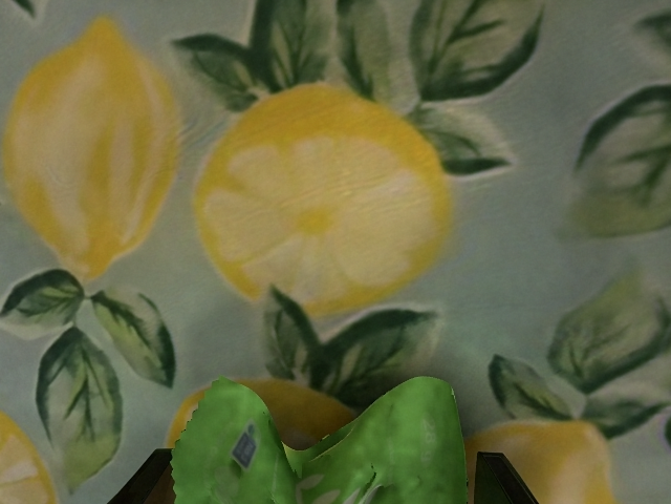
**In gripper terms, how much left/right and up/down until the tool tip points at the spot at pixel (20, 58)?**
0.110 m to the left and 0.134 m up

**Can you confirm the jaws are lined up with the spot at pixel (122, 259) to within 0.04 m?**
No

**Straight-line distance, gripper fingertips to the spot at pixel (93, 439)?**
Approx. 0.090 m

**Determine if the end effector, advanced 0.01 m along its pointing direction, would still be short of the spot at pixel (20, 58).**
Yes

**How far forward of the tool tip is the spot at pixel (122, 259), along the tool axis?**
Approx. 0.016 m

